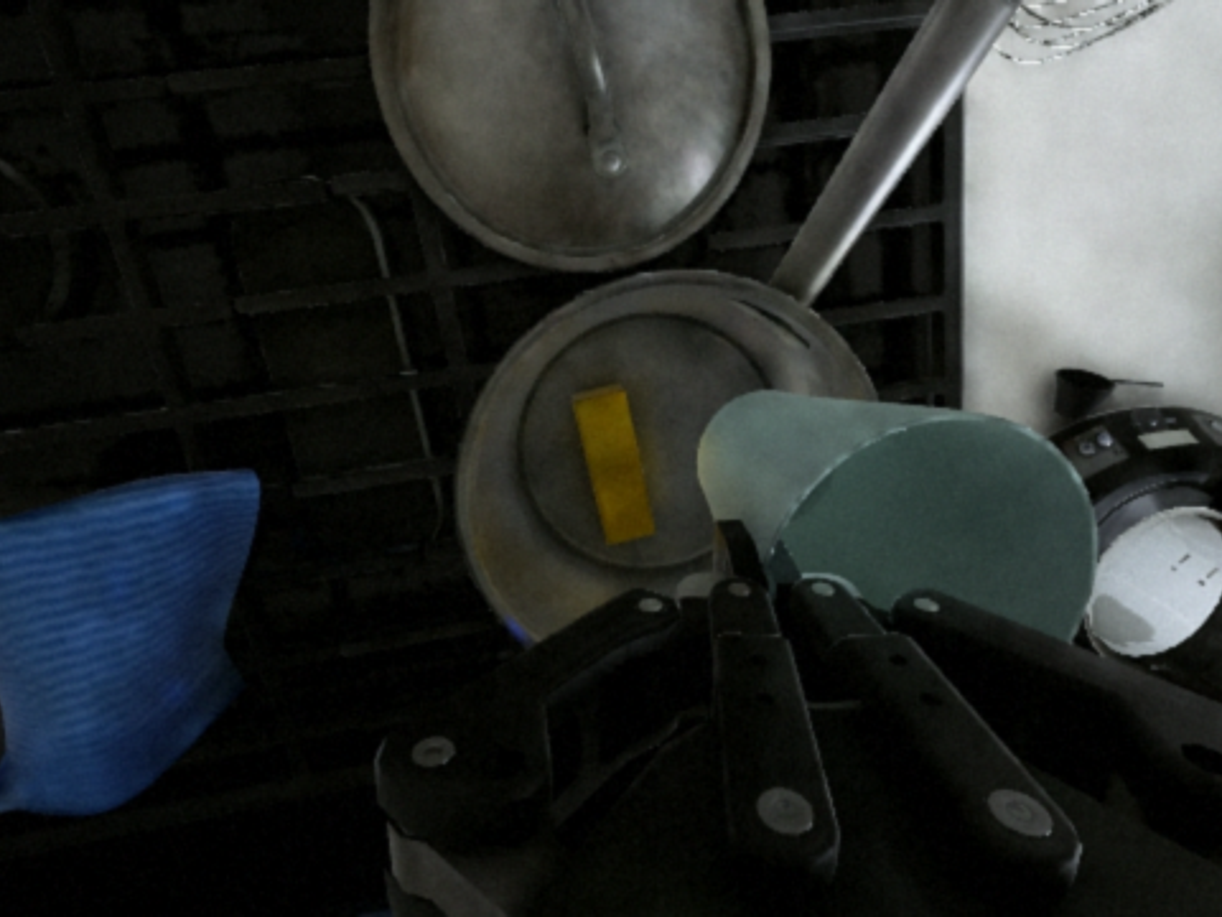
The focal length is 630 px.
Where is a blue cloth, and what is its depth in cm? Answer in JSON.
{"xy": [57, 622], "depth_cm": 27.0}
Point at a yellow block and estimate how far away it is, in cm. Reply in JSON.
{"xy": [596, 408], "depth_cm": 32.9}
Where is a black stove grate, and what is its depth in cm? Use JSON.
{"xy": [945, 243], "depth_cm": 36.4}
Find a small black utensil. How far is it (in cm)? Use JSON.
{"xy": [1083, 396], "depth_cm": 40.8}
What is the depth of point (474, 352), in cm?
40.8
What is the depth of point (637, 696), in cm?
11.8
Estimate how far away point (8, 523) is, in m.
0.26
